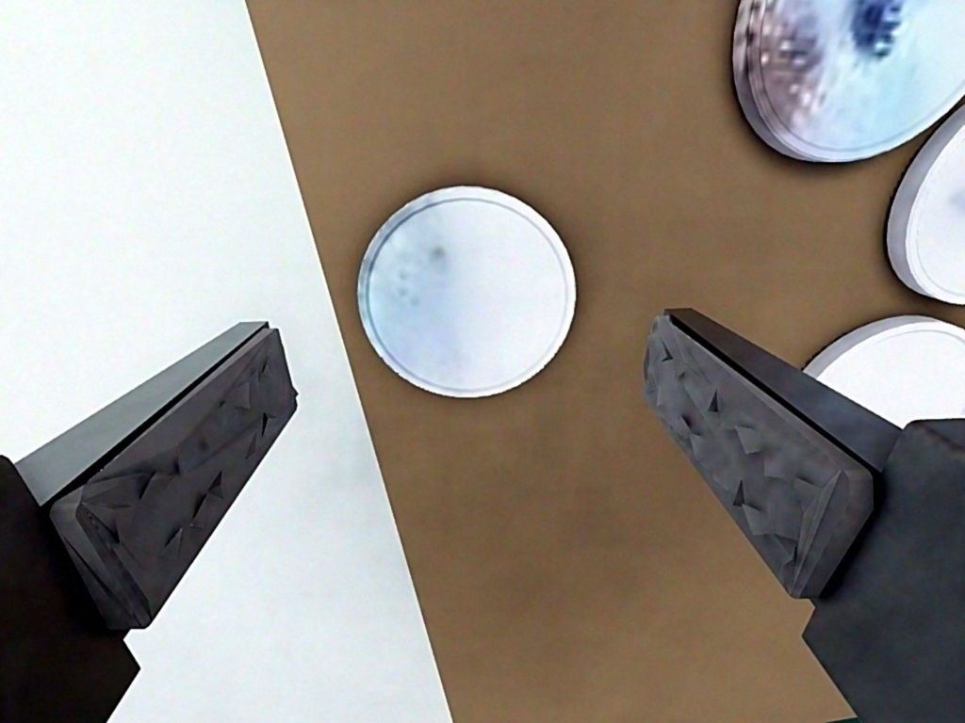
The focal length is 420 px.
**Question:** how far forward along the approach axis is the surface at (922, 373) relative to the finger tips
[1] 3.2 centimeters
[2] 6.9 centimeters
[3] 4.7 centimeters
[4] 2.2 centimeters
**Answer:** [1] 3.2 centimeters

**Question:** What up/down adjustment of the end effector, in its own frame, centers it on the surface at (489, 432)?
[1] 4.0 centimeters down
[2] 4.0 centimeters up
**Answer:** [1] 4.0 centimeters down

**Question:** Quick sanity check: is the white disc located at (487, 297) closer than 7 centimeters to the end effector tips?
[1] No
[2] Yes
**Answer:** [2] Yes

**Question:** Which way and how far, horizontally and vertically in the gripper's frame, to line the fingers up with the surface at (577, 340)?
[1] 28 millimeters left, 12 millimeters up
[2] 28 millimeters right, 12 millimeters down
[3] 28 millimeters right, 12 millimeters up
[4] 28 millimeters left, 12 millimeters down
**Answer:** [2] 28 millimeters right, 12 millimeters down

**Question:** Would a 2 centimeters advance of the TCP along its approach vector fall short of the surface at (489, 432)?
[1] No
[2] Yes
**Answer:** [2] Yes

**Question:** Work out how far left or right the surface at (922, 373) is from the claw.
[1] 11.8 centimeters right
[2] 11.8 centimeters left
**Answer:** [1] 11.8 centimeters right

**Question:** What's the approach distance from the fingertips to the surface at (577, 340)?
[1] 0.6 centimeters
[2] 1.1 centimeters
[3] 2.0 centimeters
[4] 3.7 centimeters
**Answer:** [4] 3.7 centimeters

